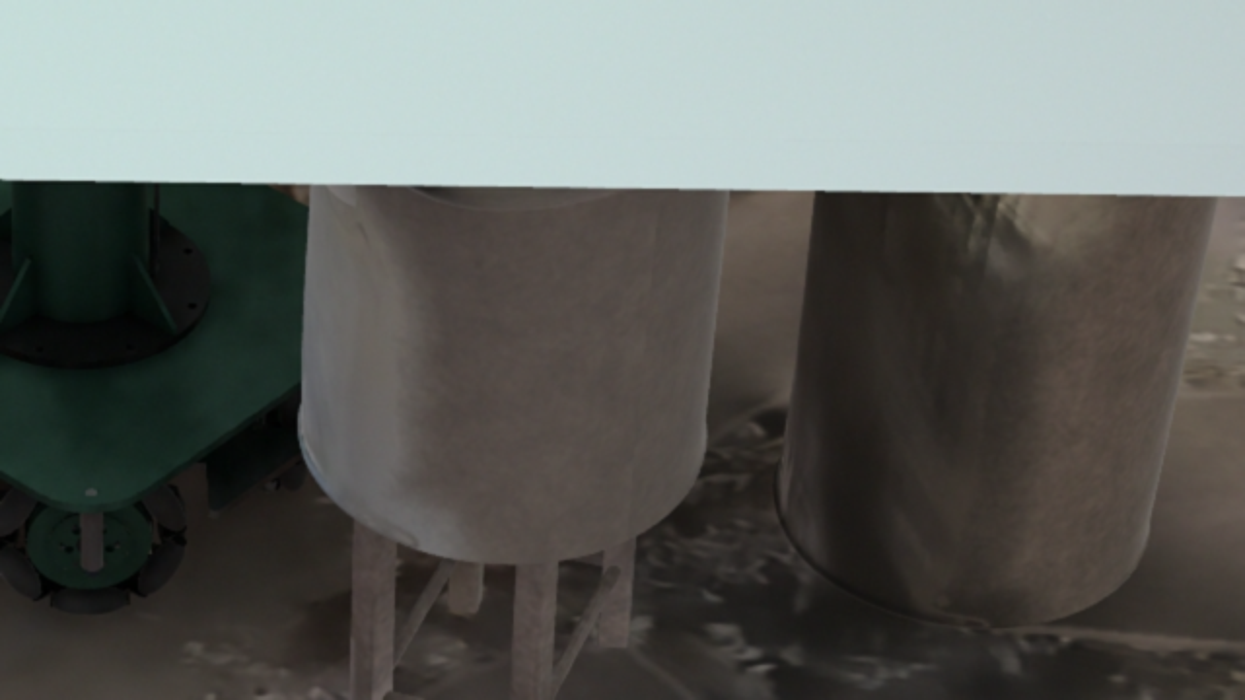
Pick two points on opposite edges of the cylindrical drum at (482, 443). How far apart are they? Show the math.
True size ≈ 36.4 cm
Endpoints: (299, 441), (705, 446)
Size in the image = √((705 - 299)² + (446 - 441)²) = 406 px
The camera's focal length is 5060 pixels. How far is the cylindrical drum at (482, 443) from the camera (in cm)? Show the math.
Distance from the camera = focal length · true size / size in the image = 5060 · 36.4 / 406 = 453.7 cm
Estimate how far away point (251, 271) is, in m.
4.924
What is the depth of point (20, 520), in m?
4.775
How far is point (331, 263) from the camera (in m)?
4.390
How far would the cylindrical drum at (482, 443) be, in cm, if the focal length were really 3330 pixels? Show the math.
Distance from the camera = focal length · true size / size in the image = 3330 · 36.4 / 406 = 298.6 cm
